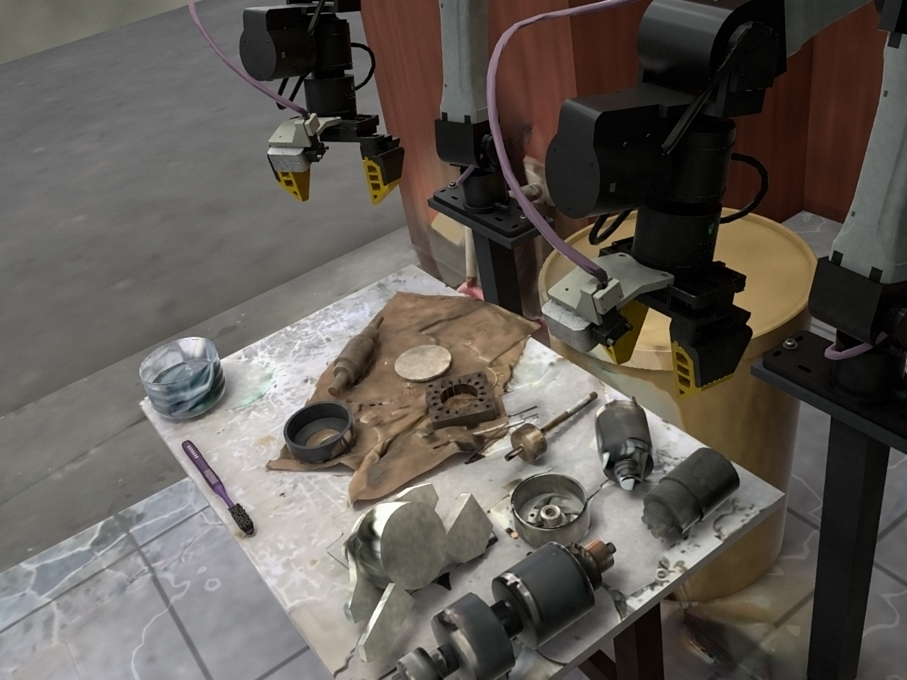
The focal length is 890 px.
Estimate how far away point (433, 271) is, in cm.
227.0
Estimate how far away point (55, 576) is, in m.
1.523
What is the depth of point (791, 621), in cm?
121.4
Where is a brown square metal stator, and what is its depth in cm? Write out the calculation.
Location: (477, 380)
Endpoints: (428, 408), (491, 394)
Apparent size = sqrt((491 - 428)**2 + (408 - 394)**2) = 65 px
Real size ~ 6.8 cm
Depth = focal length * real size / apparent size = 890 * 6.8 / 65 = 93.1 cm
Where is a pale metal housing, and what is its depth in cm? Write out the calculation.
Location: (398, 540)
Endpoints: (357, 521), (425, 585)
Apparent size = sqrt((425 - 357)**2 + (585 - 521)**2) = 93 px
Real size ~ 7.9 cm
Depth = focal length * real size / apparent size = 890 * 7.9 / 93 = 75.6 cm
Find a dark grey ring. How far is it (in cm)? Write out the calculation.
Location: (324, 452)
Endpoints: (286, 443), (354, 421)
Apparent size = sqrt((354 - 286)**2 + (443 - 421)**2) = 71 px
Real size ~ 7.3 cm
Depth = focal length * real size / apparent size = 890 * 7.3 / 71 = 91.5 cm
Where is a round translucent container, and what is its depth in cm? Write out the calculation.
Location: (182, 364)
Endpoints: (147, 393), (221, 363)
Apparent size = sqrt((221 - 147)**2 + (393 - 363)**2) = 80 px
Real size ~ 8.8 cm
Depth = focal length * real size / apparent size = 890 * 8.8 / 80 = 97.9 cm
